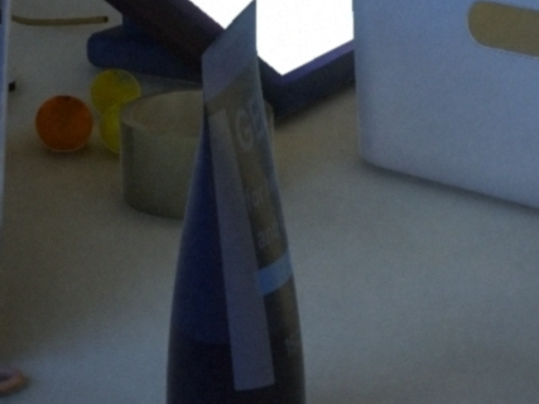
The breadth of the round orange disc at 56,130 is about 3.5 cm.
